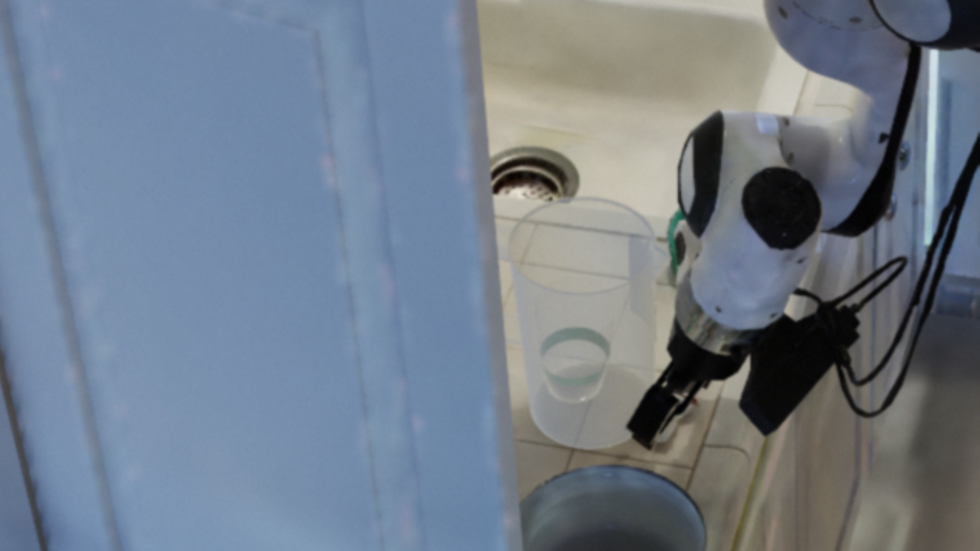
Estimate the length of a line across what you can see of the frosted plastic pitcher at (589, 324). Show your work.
True size ≈ 23.0 cm
Edge pixels: (579, 197), (600, 447)
Size in pixels = √((600 - 579)² + (447 - 197)²) = 251 px
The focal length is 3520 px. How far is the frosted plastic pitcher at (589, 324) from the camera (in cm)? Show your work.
Depth = focal length × true size / size in pixels = 3520 × 23.0 / 251 = 322.5 cm
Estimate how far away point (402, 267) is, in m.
2.030
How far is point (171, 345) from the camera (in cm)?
220.0
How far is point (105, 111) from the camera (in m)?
2.072
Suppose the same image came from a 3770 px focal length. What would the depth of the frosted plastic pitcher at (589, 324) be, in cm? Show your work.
Depth = focal length × true size / size in pixels = 3770 × 23.0 / 251 = 345.5 cm
